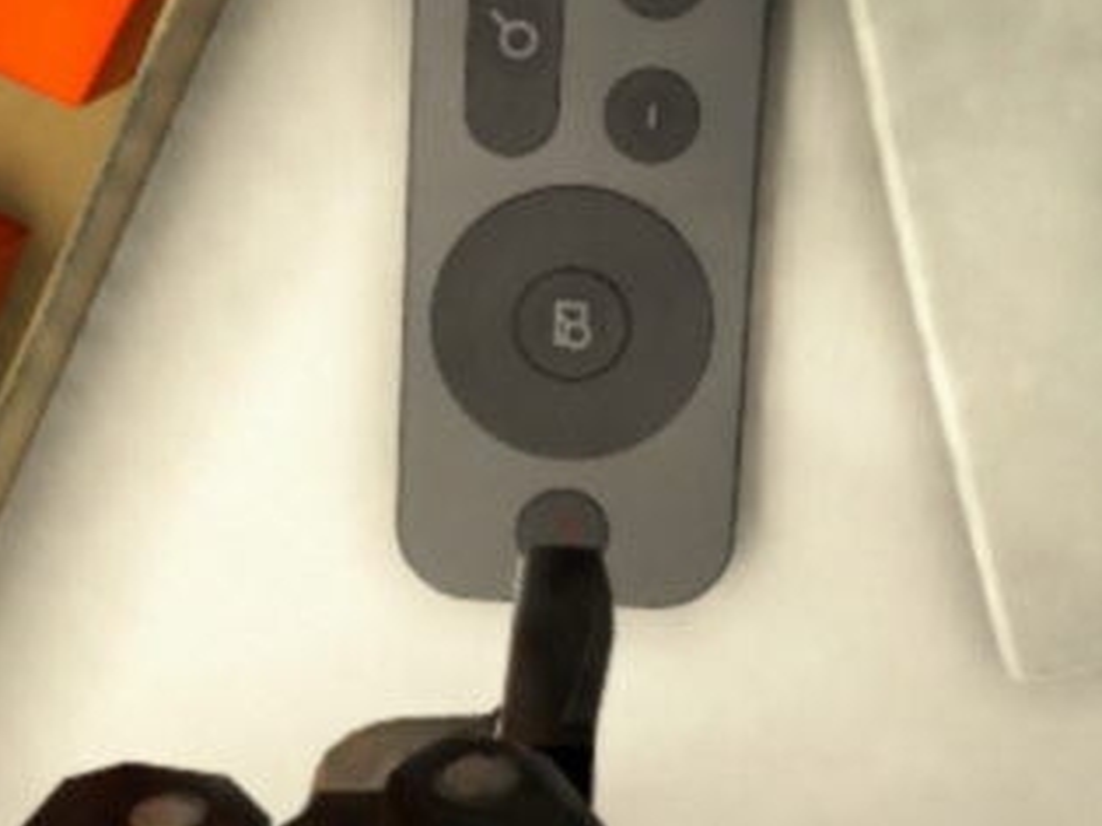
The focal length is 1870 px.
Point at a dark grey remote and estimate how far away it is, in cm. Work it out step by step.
Location: (561, 138)
Edges: (409, 84), (762, 98)
Apparent size = sqrt((762 - 409)^2 + (98 - 84)^2) = 353 px
Real size: about 4.8 cm
Distance = focal length * real size / apparent size = 1870 * 4.8 / 353 = 25.4 cm
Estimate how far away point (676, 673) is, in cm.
27.6
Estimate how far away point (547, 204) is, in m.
0.255
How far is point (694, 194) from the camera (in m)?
0.256
